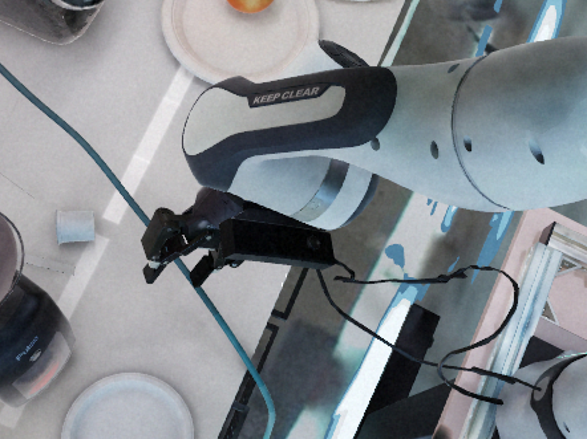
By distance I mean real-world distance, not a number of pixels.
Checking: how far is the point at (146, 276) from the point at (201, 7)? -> 46 centimeters
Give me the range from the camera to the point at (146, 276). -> 102 centimeters
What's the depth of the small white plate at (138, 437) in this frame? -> 111 centimeters
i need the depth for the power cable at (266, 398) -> 117 centimeters
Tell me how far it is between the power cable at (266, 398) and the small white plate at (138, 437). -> 17 centimeters
